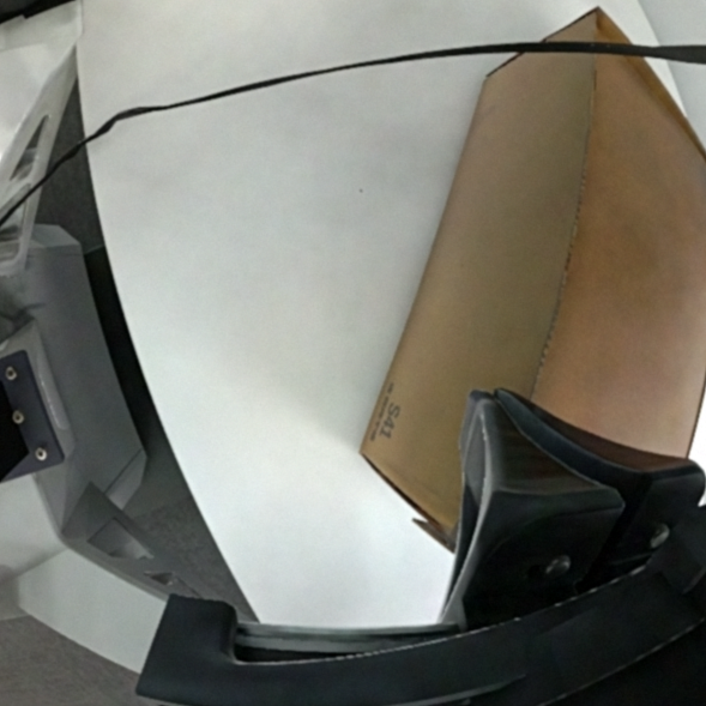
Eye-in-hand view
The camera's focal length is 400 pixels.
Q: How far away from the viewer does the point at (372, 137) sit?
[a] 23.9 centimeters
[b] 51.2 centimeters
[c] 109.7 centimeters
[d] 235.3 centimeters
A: a
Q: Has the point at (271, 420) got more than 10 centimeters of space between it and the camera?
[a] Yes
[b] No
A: a
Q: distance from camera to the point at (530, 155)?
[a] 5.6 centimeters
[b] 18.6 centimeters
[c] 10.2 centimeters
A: b
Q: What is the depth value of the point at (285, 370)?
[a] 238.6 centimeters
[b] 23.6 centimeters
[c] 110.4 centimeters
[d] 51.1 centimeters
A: b
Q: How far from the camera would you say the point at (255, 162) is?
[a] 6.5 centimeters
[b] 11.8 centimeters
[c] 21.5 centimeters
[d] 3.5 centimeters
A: c
